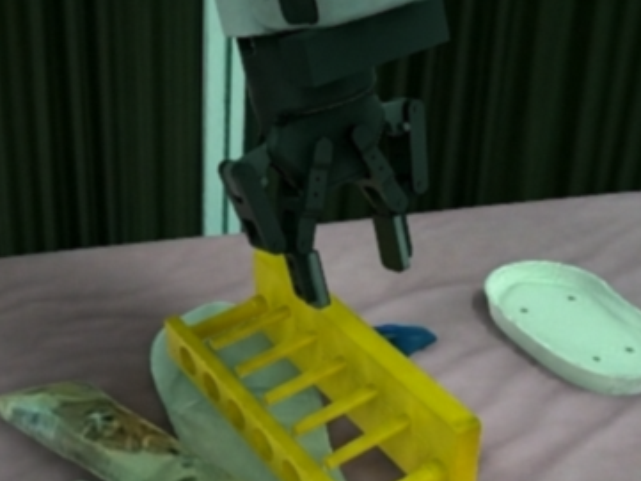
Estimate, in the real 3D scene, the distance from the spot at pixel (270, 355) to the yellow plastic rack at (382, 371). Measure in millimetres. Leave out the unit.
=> 80
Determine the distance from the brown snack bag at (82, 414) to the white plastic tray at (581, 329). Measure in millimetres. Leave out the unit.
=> 390
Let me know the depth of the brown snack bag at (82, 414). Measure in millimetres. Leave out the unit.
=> 652
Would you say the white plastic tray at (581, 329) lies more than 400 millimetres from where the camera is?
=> yep
